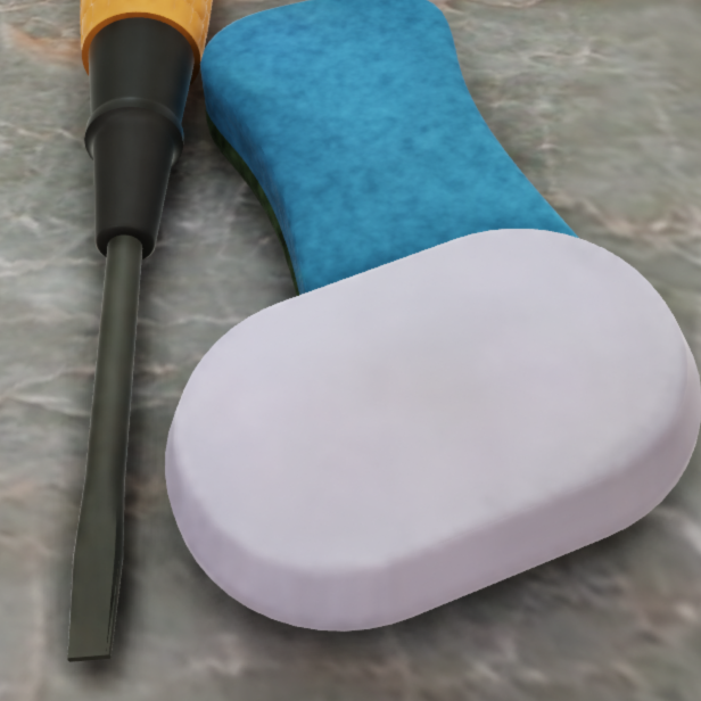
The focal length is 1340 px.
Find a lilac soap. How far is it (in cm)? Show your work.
Position in the image: (463, 369)
Edge pixels: (178, 526), (679, 326)
Size in pixels = sqrt((679 - 178)^2 + (526 - 326)^2) = 539 px
Actual size: about 5.8 cm
Distance = focal length * actual size / size in pixels = 1340 * 5.8 / 539 = 14.4 cm
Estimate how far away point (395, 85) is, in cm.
19.7
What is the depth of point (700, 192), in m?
0.20
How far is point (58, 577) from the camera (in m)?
0.16
